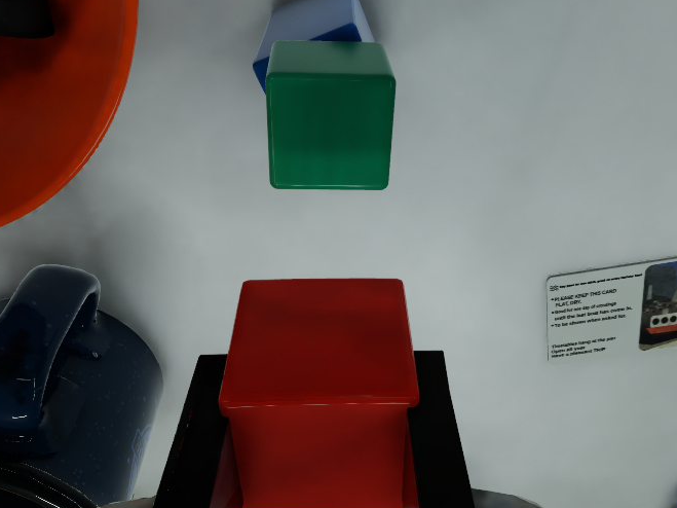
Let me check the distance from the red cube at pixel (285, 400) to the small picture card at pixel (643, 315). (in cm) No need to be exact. 25 cm.
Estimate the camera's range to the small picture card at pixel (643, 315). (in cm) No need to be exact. 29 cm.
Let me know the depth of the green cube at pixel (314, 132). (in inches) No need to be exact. 6 in.
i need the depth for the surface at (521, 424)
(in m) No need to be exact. 0.33 m.
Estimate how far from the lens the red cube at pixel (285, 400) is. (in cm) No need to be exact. 9 cm.
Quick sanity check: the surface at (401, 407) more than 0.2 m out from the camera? No.
